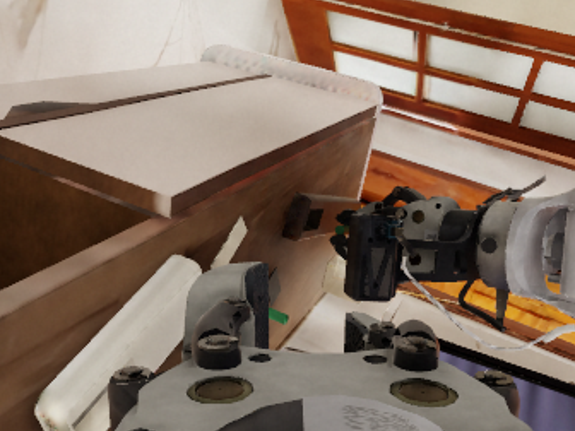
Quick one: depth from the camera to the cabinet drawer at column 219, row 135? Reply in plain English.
The range from the camera to the cabinet drawer at column 219, row 135 is 48 centimeters.

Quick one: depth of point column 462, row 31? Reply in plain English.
The range from the camera to point column 462, row 31 is 172 centimeters.

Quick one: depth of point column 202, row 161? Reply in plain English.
The range from the camera to point column 202, row 161 is 41 centimeters.

